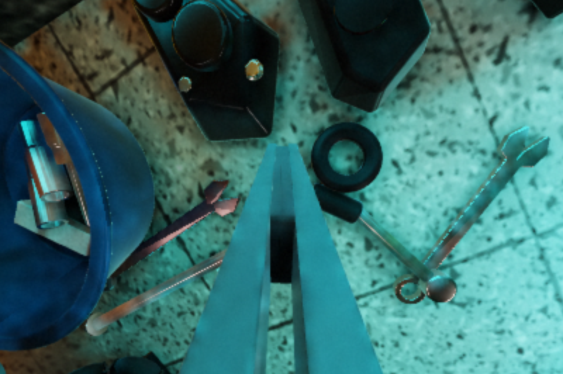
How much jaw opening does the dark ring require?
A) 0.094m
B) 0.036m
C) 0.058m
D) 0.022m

C

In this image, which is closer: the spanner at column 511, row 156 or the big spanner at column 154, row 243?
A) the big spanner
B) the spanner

B

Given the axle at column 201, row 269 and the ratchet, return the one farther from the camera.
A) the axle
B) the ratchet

A

